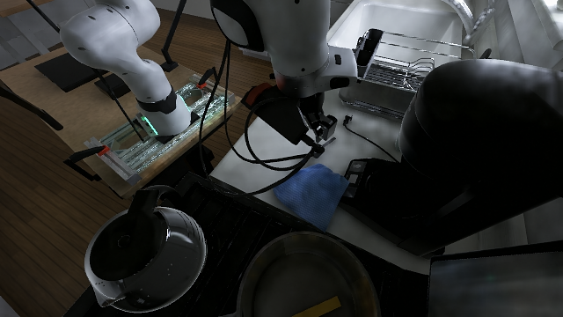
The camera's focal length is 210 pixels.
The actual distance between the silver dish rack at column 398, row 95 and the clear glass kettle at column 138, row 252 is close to 67.6 cm.
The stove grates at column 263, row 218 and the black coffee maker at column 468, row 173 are 36.5 cm apart.
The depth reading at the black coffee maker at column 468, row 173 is 27.4 cm.
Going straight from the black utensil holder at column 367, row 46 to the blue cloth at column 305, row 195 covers 55.6 cm.
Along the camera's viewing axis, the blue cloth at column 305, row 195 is 50.9 cm out.
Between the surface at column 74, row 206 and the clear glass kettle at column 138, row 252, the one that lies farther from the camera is the surface at column 74, row 206.
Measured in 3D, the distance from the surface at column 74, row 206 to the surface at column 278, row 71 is 196.1 cm.
